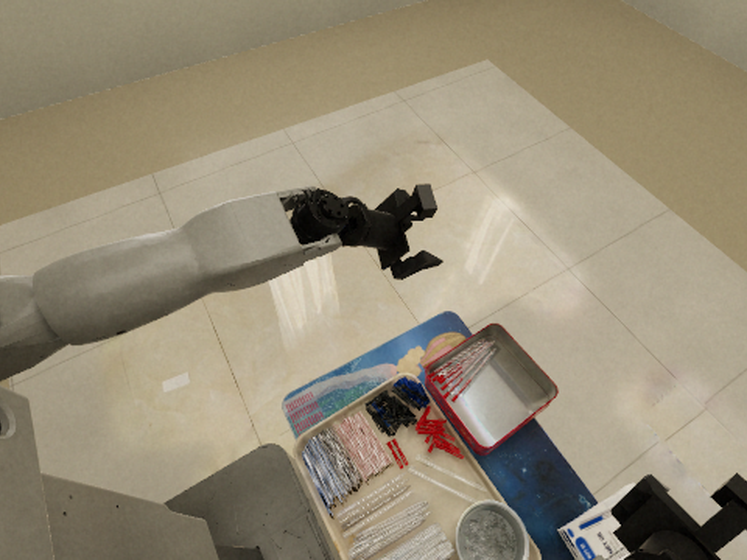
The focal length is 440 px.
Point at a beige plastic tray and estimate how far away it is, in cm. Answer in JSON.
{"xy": [448, 515], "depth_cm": 75.4}
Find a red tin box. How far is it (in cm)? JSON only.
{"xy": [506, 395], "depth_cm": 87.1}
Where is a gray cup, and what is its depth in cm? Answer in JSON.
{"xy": [515, 523], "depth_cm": 70.8}
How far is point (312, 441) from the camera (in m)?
0.818
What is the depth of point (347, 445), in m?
0.814
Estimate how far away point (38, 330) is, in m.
0.460
